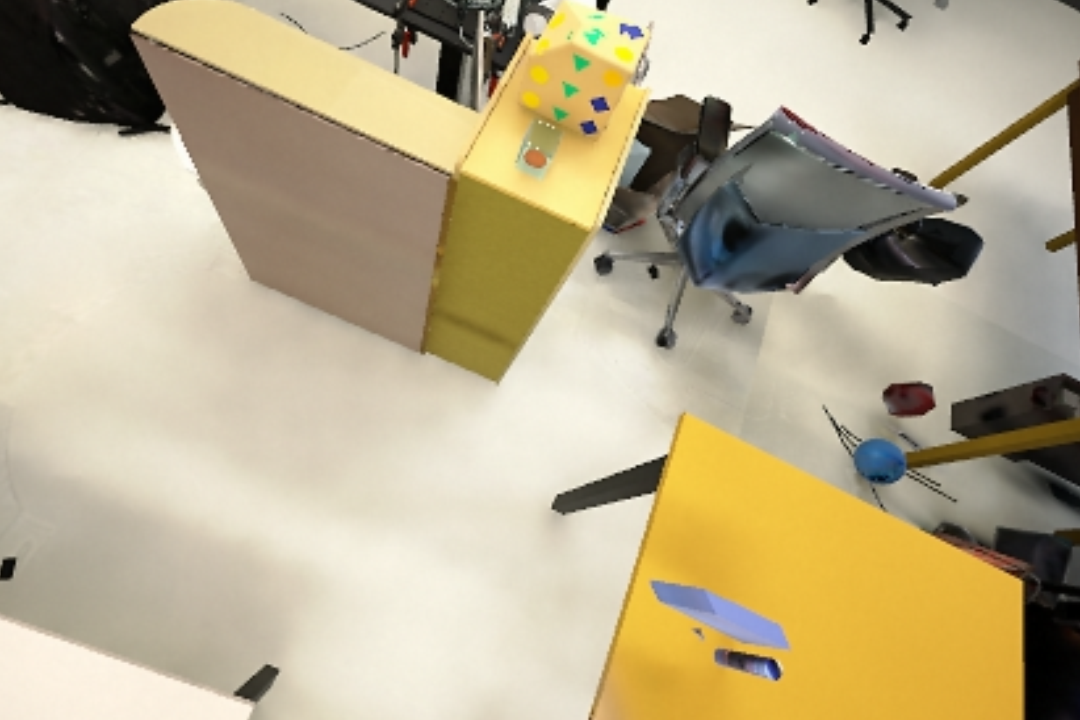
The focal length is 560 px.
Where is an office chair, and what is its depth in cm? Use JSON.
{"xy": [787, 187], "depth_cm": 142.1}
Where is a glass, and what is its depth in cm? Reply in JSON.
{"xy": [534, 151], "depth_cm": 96.6}
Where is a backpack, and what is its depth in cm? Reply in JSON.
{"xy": [24, 45], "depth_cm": 173.7}
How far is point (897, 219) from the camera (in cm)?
143.2
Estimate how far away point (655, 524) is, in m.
0.911
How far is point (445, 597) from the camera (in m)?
1.630
